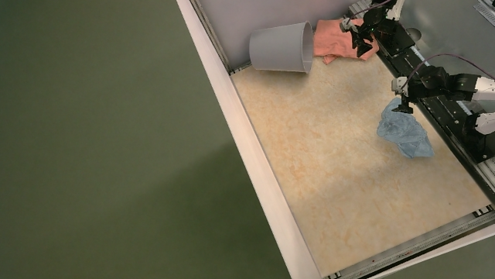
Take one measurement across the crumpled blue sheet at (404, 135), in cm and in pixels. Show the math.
True span: about 24.5 cm
Edge pixels: (384, 110), (420, 156)
Span in the image = sqrt((420 - 384)^2 + (156 - 110)^2) = 58 px
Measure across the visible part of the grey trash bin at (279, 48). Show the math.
True span: about 20.8 cm
Edge pixels: (281, 26), (281, 70)
Span in the image = 70 - 26 = 44 px
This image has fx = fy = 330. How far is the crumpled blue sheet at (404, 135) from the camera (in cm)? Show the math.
Depth = focal length * true span / span in the image = 330 * 24.5 / 58 = 139.4 cm
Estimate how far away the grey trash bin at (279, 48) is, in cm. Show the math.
Depth = focal length * true span / span in the image = 330 * 20.8 / 44 = 156.0 cm
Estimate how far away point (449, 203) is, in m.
1.279
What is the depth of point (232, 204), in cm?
230.1
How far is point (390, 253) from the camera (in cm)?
131.0
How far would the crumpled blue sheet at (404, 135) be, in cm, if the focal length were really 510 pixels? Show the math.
Depth = focal length * true span / span in the image = 510 * 24.5 / 58 = 215.4 cm
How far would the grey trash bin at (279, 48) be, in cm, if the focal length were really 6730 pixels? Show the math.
Depth = focal length * true span / span in the image = 6730 * 20.8 / 44 = 3181.5 cm
